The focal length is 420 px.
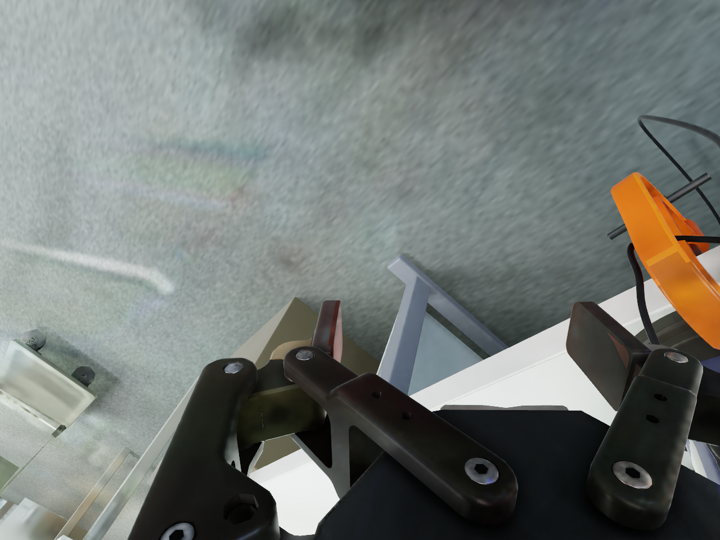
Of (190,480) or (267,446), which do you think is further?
(267,446)

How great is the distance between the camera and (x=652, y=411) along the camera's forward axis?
86 millimetres

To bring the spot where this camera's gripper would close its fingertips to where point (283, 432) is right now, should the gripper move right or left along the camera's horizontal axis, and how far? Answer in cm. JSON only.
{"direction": "left", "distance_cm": 5.7}

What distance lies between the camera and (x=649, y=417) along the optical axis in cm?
8.5

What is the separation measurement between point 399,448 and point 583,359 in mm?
100

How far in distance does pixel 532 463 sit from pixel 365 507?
0.034 meters

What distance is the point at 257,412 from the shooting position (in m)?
0.111

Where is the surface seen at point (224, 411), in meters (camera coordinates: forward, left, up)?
(0.094, 0.031, -0.032)

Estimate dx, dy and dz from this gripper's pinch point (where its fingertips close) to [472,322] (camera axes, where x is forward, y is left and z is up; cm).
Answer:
(115.4, -31.8, -14.8)

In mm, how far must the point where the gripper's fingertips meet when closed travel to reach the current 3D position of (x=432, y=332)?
1216

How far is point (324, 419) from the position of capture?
121mm

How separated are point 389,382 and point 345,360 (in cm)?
55.1

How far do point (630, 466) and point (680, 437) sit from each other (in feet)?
0.051

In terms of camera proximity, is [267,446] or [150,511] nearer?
[150,511]

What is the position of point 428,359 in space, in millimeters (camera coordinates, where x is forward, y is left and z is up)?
(1289, -212, -276)

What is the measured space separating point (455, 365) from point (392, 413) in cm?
132.9

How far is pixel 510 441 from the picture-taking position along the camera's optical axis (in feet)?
0.288

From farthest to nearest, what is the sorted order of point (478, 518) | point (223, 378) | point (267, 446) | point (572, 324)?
1. point (267, 446)
2. point (572, 324)
3. point (223, 378)
4. point (478, 518)

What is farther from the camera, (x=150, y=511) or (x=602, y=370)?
(x=602, y=370)

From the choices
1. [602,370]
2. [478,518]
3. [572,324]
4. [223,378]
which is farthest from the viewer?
[572,324]

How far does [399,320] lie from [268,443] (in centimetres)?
49.9

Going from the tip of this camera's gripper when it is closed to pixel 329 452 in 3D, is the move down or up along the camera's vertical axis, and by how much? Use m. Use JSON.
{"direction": "down", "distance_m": 0.033}

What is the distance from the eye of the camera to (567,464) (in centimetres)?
8.2

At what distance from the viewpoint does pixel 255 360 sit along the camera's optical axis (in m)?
1.297

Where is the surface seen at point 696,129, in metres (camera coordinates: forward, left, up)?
(0.415, -0.332, 0.139)

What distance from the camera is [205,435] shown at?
0.286ft

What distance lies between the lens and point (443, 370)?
4.284 ft
